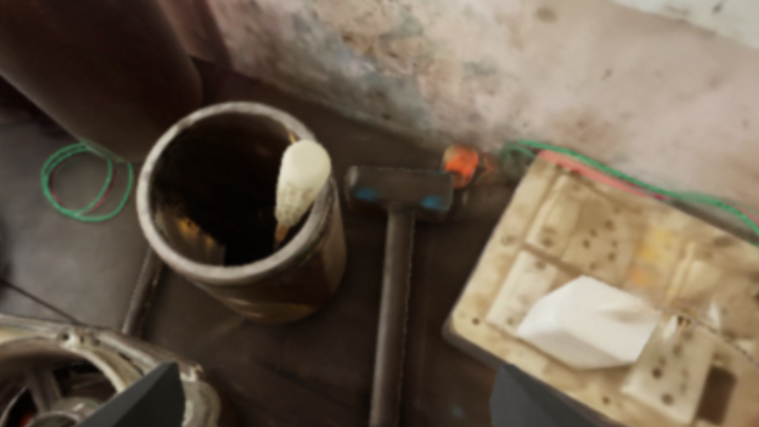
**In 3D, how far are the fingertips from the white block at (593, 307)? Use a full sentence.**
The distance from the fingertips to the white block at (593, 307) is 20.3 centimetres.

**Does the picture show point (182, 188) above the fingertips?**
Yes.

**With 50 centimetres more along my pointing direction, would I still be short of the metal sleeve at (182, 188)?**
no

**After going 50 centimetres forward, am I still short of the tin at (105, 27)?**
no

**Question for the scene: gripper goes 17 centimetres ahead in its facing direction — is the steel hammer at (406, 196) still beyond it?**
yes

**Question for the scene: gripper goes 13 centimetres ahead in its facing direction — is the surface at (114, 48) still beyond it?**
yes

